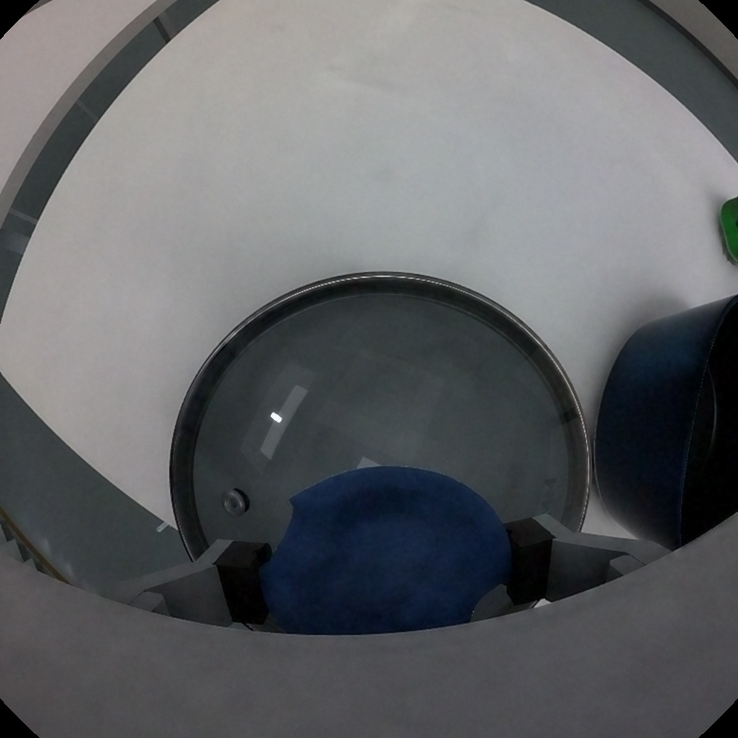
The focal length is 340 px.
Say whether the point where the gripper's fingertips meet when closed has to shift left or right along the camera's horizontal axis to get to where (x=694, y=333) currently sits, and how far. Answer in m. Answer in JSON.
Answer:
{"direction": "right", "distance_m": 0.157}

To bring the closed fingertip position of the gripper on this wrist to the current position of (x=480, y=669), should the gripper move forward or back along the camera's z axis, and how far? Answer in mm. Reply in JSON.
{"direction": "back", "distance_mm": 59}

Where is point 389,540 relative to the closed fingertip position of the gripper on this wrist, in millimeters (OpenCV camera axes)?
(1, -9, -6)

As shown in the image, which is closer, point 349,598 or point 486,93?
point 349,598

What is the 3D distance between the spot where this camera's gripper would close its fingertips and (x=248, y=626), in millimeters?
88

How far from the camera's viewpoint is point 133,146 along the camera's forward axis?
7.27 inches

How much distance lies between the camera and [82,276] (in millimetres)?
183

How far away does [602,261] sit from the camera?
0.611 ft

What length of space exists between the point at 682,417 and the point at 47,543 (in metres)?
1.96

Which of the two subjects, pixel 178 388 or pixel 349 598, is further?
pixel 178 388

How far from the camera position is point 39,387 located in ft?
0.59

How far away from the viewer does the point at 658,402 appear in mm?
124

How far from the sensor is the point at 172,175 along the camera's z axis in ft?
0.60

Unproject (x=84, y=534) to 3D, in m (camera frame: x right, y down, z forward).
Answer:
(-1.144, 0.666, 0.914)

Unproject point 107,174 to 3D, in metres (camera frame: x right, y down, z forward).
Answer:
(-0.210, -0.156, 0.184)

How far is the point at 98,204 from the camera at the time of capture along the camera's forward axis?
7.23 inches

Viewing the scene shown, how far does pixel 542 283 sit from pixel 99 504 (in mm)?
1440

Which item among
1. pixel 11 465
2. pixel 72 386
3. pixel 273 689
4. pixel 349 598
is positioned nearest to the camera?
pixel 273 689

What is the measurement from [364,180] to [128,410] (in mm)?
209

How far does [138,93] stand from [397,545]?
38.0cm

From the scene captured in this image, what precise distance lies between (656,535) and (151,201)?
1.208 ft

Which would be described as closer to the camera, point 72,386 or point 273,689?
point 273,689

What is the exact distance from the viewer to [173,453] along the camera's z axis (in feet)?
0.38

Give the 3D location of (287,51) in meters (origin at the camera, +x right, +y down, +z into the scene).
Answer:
(-0.066, -0.259, 0.187)

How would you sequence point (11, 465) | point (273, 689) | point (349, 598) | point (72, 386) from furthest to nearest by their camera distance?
point (11, 465) → point (72, 386) → point (349, 598) → point (273, 689)

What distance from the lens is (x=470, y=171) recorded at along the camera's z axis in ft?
0.61

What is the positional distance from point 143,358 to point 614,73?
0.50 m
